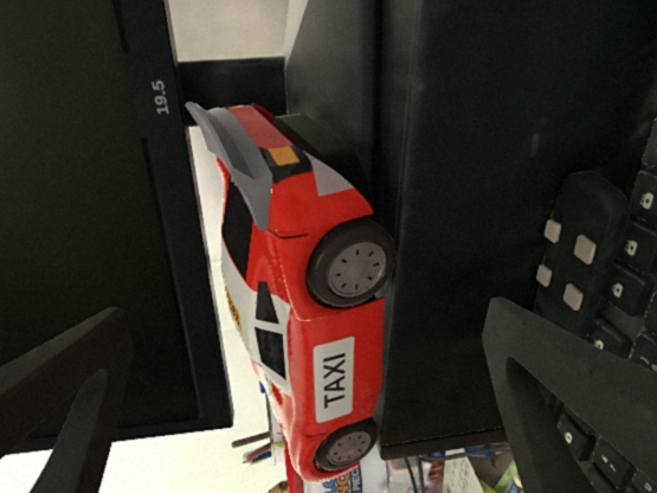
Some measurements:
The red toy car at (x=292, y=280) and the spot at (x=387, y=51) are 9.8 cm apart.
Measured in 3D, the distance from the spot at (x=392, y=157) to the black remote control at (x=600, y=232) is 8.4 cm.
Relative to the camera, the black remote control at (x=600, y=232) sits at a depth of 17.8 cm.
The camera is separated from the red toy car at (x=292, y=280) by 18.8 cm.
Along the camera's viewing axis, the spot at (x=98, y=61) is 23.1 cm out.
The estimated depth of the spot at (x=539, y=95) from the camera is 17.4 cm.
A straight line from the spot at (x=98, y=61) to the spot at (x=601, y=39) would be 21.8 cm long.
The image puts the spot at (x=601, y=39) at a depth of 16.7 cm.
